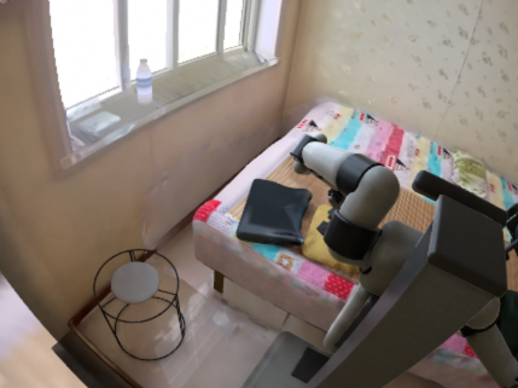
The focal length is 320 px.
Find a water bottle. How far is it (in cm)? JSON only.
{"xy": [143, 77], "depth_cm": 120.7}
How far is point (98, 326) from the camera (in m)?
1.333
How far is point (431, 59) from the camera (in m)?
1.727
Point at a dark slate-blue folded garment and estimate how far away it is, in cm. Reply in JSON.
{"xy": [267, 208], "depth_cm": 123.3}
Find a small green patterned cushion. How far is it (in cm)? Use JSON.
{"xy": [471, 167], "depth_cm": 171.6}
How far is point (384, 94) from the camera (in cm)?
204.2
